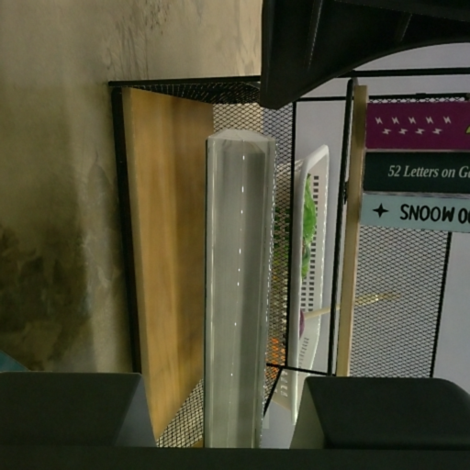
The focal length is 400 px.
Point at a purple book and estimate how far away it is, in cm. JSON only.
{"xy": [450, 123], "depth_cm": 21.7}
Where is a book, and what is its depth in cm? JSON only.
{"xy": [246, 292], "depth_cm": 8.2}
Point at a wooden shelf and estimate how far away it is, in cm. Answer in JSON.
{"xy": [170, 173], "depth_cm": 33.2}
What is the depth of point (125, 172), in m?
0.29
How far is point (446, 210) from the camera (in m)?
0.23
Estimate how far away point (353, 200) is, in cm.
24.5
